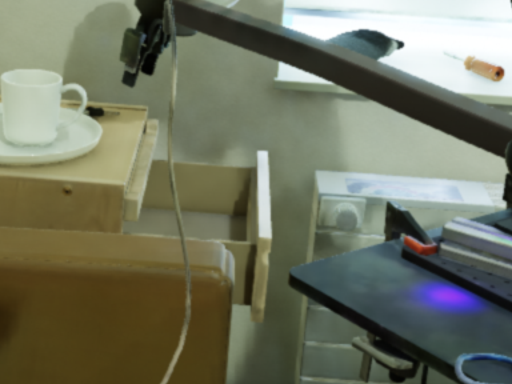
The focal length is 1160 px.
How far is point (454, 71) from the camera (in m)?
2.20
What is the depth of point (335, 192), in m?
2.02
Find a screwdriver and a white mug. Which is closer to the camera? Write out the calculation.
Screwdriver: at (486, 71), depth ≈ 214.0 cm
White mug: at (22, 123), depth ≈ 173.5 cm
Compare the depths: 173.5 < 214.0
Closer to the camera: white mug
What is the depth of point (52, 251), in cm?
151.4
